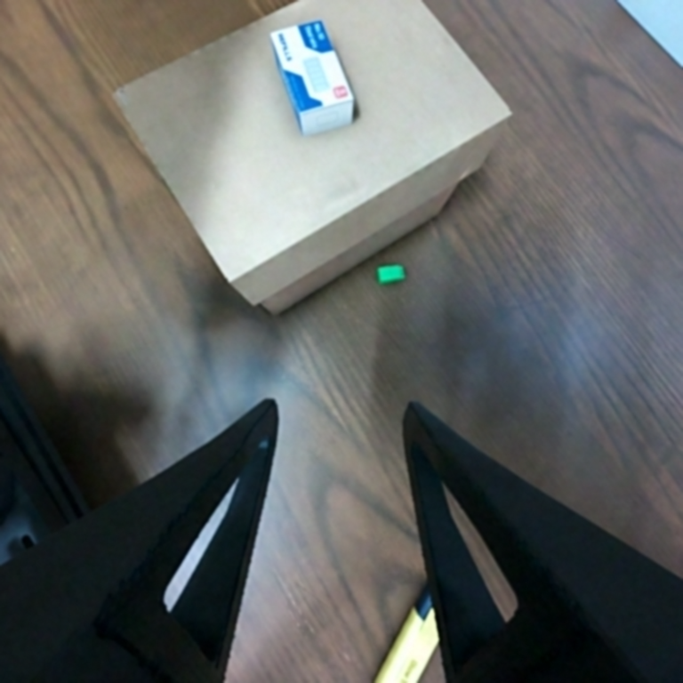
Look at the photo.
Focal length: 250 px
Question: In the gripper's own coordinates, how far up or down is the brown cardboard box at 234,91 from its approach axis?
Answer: up: 13.1 centimetres

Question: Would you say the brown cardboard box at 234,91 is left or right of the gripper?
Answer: left

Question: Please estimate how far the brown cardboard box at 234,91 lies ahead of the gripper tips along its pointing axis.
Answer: ~12.9 centimetres

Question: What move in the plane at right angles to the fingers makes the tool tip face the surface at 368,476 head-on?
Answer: right: 2.4 centimetres, then down: 13.7 centimetres

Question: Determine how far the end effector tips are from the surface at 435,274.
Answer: ~19.5 centimetres

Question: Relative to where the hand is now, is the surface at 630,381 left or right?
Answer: right

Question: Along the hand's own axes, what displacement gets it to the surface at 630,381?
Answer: right: 27.2 centimetres, then down: 7.4 centimetres, then forward: 11.5 centimetres

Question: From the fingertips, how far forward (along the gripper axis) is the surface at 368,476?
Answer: ~6.3 centimetres

